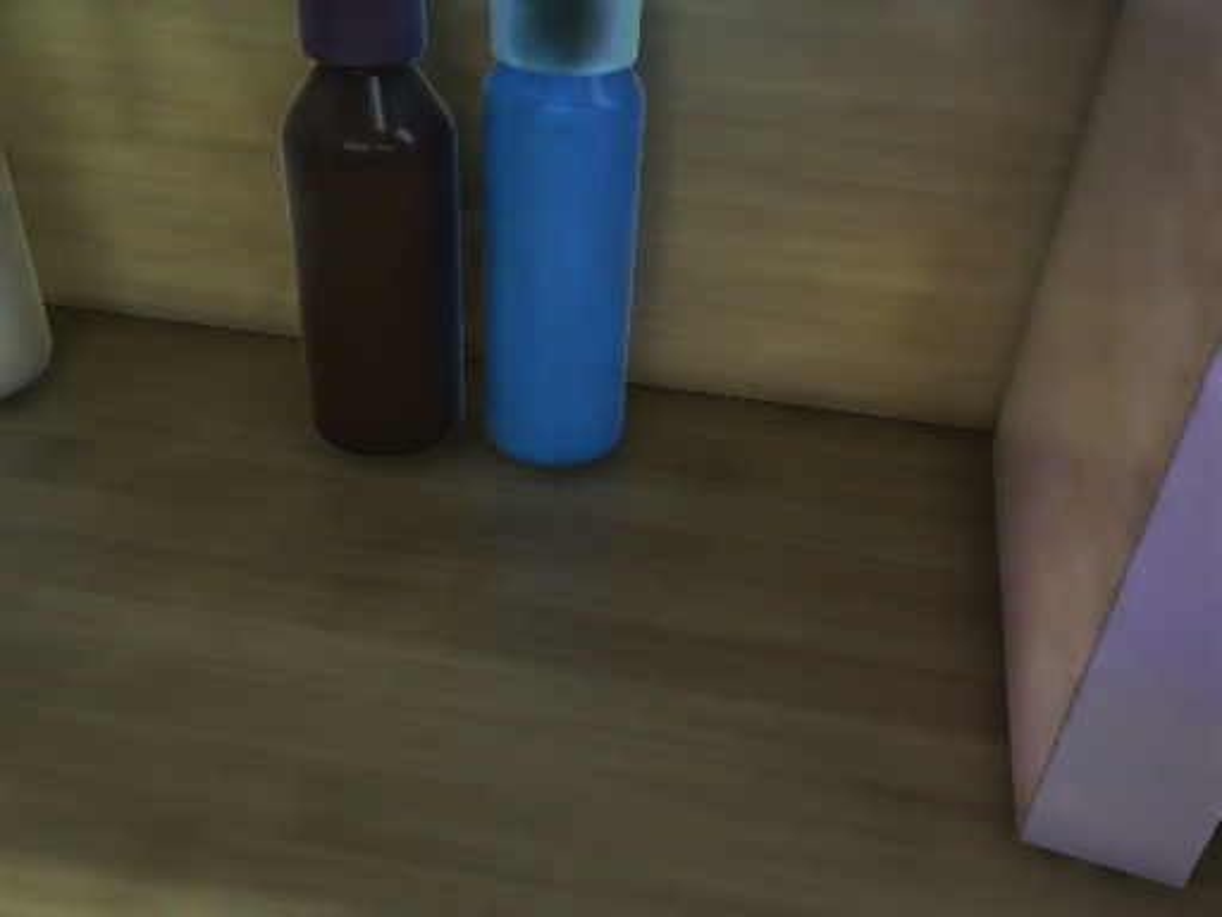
Depth reading at the blue bottle seen at [578, 223], in millimeters? 279 millimeters
From this photo, how wide is the blue bottle seen at [578, 223], in millimeters? 39 millimeters
teleop here, will the dark brown bottle seen at [395, 216] fit between the pads at 22 millimeters open? (yes/no) no
Give me the longest visible dimension of the dark brown bottle seen at [395, 216]. [millimeters] 103 millimeters
